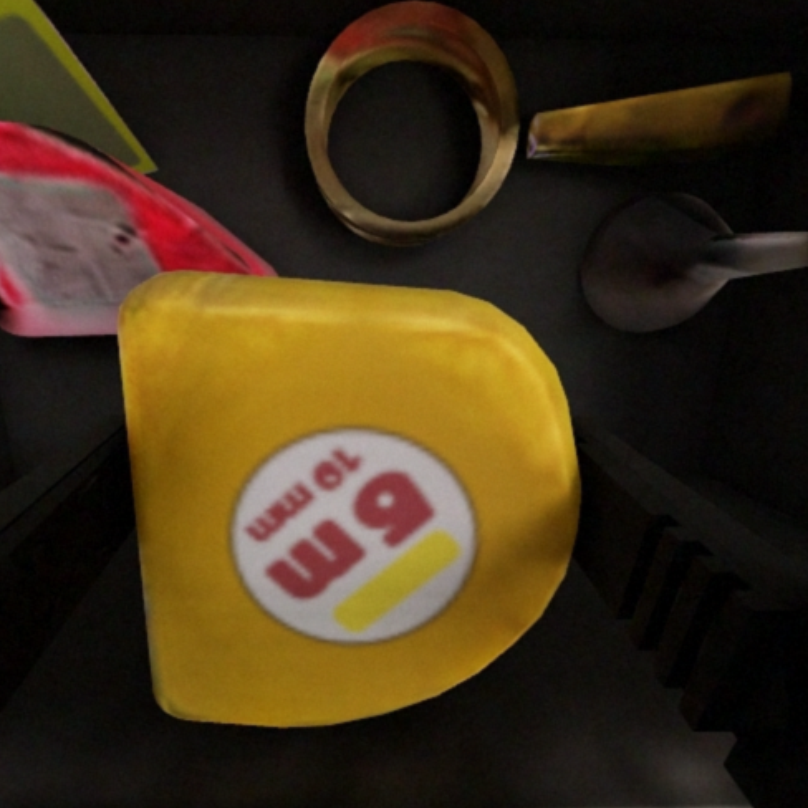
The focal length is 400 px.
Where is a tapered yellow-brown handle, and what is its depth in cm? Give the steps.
Position in the image: (669, 134)
Edges: (655, 94), (666, 163)
Span in pixels = √((666 - 655)² + (163 - 94)²) = 70 px
Physical span ≈ 2.8 cm
Depth = focal length · physical span / span in pixels = 400 · 2.8 / 70 = 16.0 cm
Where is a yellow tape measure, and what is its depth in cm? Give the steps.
Position in the image: (428, 538)
Edges: (135, 509), (577, 465)
Span in pixels = √((577 - 135)² + (509 - 465)²) = 444 px
Physical span ≈ 6.1 cm
Depth = focal length · physical span / span in pixels = 400 · 6.1 / 444 = 5.5 cm
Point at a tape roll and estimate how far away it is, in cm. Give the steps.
Position in the image: (451, 37)
Edges: (309, 156), (516, 87)
Span in pixels = √((516 - 309)² + (156 - 87)²) = 218 px
Physical span ≈ 8.3 cm
Depth = focal length · physical span / span in pixels = 400 · 8.3 / 218 = 15.2 cm
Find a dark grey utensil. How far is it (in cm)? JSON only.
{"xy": [676, 245], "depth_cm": 15.8}
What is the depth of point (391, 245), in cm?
18.7
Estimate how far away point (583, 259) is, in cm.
18.8
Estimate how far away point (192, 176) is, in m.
0.18
